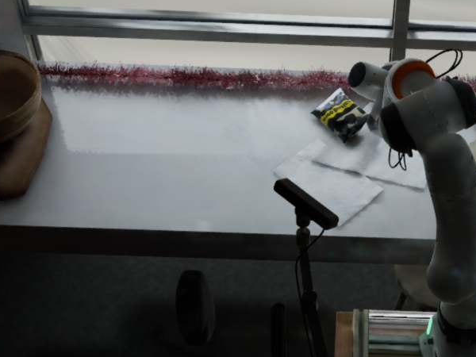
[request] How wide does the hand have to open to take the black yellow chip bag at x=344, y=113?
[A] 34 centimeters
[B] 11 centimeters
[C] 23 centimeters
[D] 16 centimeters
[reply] [B]
